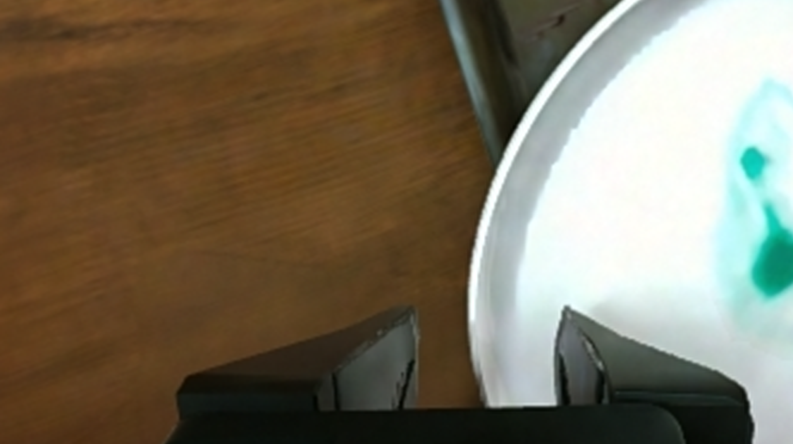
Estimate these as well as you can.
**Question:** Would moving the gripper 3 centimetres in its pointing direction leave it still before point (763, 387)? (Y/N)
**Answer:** Y

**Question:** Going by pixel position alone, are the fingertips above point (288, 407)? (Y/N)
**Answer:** Y

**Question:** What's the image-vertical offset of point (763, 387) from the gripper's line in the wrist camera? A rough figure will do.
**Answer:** 5 centimetres down

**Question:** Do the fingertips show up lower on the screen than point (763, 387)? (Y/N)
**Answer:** N

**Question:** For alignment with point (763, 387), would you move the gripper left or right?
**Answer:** right

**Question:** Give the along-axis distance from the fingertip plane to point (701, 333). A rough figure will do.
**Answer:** 4 centimetres

